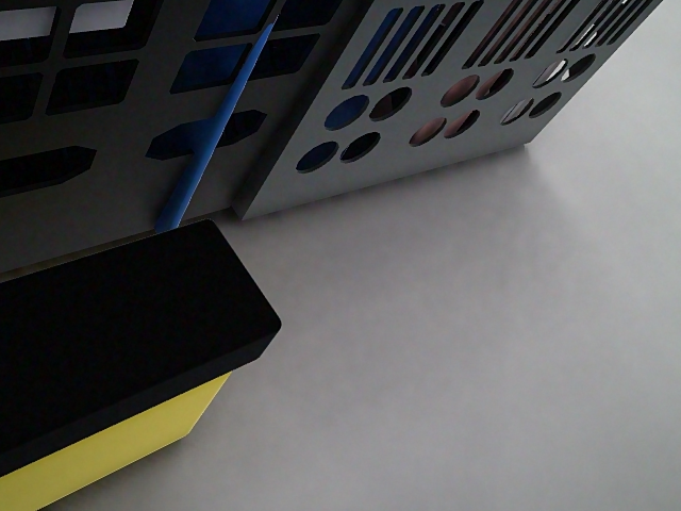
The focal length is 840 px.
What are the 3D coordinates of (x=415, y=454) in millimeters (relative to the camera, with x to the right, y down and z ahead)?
(33, 88, 374)

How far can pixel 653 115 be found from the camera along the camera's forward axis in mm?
651

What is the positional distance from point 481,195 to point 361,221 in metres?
0.094

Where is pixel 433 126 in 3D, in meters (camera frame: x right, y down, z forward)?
(0.049, -0.069, 0.450)

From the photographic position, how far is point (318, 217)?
0.433 meters

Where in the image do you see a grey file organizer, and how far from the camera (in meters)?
[446, 49], 0.372 meters

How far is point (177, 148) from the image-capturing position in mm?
344

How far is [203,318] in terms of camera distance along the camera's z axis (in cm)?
25.3

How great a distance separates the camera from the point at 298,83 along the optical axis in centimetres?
33.4

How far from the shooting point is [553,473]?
0.402 meters

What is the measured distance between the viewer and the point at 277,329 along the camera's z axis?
26.5cm

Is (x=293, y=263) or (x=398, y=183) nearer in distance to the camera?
(x=293, y=263)

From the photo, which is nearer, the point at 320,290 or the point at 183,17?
the point at 183,17

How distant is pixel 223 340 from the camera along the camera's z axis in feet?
0.827

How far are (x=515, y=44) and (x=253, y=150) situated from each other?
0.140 m

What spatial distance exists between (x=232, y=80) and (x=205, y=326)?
0.326 feet

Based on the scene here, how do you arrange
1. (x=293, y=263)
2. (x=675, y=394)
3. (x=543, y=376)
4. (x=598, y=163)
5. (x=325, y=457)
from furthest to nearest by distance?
(x=598, y=163)
(x=675, y=394)
(x=543, y=376)
(x=293, y=263)
(x=325, y=457)

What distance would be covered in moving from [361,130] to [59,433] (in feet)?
0.712
